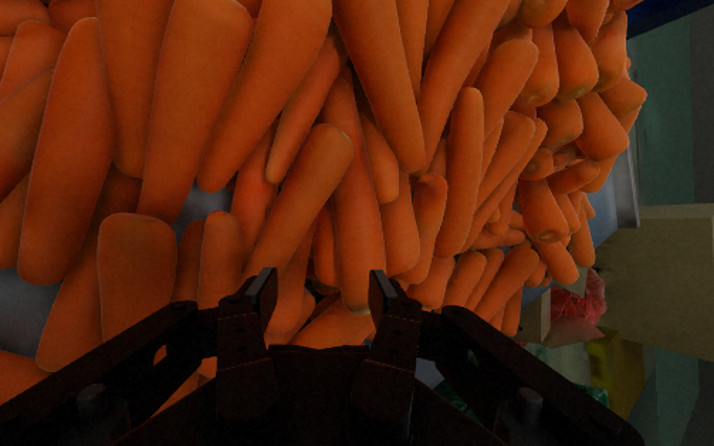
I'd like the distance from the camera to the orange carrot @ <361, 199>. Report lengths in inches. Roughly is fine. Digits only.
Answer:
9
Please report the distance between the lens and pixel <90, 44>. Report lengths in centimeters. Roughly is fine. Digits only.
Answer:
15
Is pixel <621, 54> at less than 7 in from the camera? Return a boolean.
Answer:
False
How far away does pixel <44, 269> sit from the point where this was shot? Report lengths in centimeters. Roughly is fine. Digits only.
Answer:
17
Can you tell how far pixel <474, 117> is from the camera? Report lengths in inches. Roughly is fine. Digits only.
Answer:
10
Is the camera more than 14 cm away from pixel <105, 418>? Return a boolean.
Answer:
False
